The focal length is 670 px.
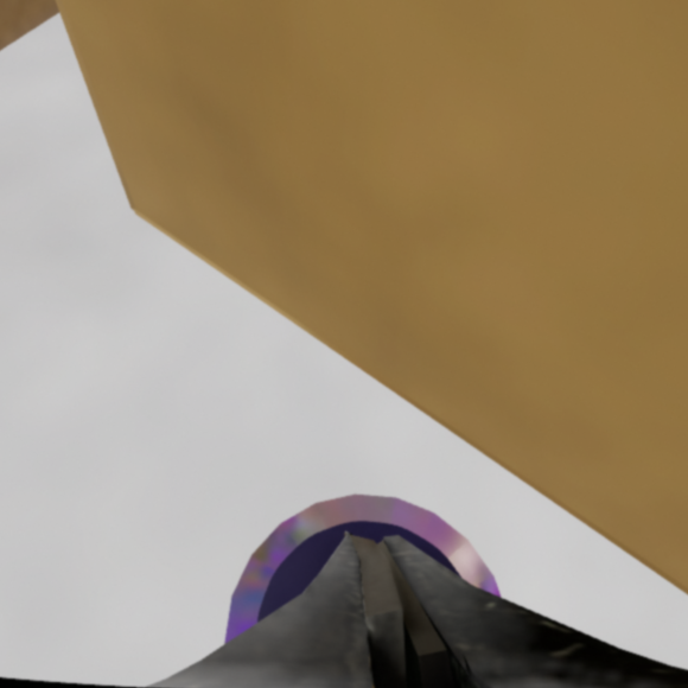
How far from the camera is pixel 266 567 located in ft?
0.383

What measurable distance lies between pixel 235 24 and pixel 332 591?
0.104 metres

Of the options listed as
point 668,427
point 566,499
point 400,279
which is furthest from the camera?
point 566,499

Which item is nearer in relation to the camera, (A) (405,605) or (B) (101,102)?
(A) (405,605)

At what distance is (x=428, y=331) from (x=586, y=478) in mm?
50

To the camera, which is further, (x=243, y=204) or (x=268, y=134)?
(x=243, y=204)

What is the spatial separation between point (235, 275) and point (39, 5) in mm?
162

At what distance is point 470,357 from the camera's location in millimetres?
152

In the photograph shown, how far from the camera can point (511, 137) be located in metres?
0.103

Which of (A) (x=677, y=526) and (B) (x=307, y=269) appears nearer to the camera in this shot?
(A) (x=677, y=526)

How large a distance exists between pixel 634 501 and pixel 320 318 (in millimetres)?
91

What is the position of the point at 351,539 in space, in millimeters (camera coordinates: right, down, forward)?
(1, 30, 102)

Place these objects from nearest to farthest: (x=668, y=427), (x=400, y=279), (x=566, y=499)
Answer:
(x=668, y=427) < (x=400, y=279) < (x=566, y=499)

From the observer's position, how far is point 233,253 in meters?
0.195

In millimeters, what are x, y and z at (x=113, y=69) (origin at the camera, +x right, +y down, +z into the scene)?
(-57, -68, 167)

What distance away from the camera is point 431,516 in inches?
4.81

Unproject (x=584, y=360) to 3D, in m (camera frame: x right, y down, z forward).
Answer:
(0.045, 0.003, 0.128)

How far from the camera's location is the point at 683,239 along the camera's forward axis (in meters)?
0.096

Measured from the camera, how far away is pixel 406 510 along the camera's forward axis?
123 millimetres

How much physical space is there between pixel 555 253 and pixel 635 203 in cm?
1.8

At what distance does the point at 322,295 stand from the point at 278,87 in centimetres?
6.1

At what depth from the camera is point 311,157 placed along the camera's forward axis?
13.9 centimetres

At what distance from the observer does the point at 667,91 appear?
0.083 meters
